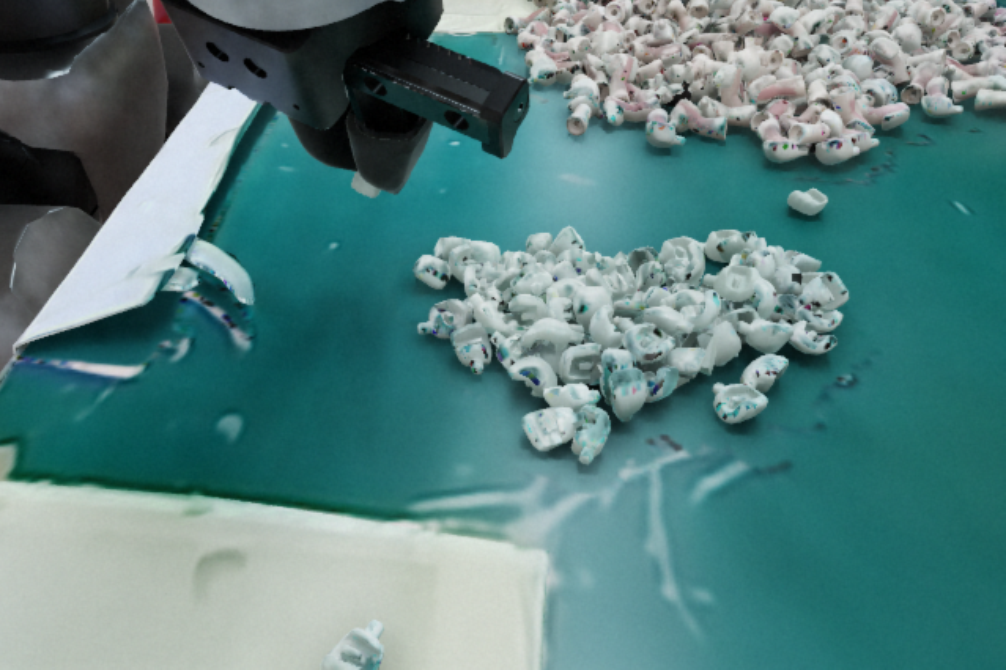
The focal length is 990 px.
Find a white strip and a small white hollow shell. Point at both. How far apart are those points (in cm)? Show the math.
White strip: at (172, 186), depth ≈ 34.8 cm
Small white hollow shell: at (745, 400), depth ≈ 25.9 cm
Difference in the image plane ≈ 18.4 cm
Depth difference = 34.8 - 25.9 = 8.9 cm
Total distance = √(difference in the image plane² + depth difference²) = √(18.4² + 8.9²) = 20.4 cm
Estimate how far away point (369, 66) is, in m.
0.208
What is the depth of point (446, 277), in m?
0.310
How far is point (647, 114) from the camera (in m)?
0.402
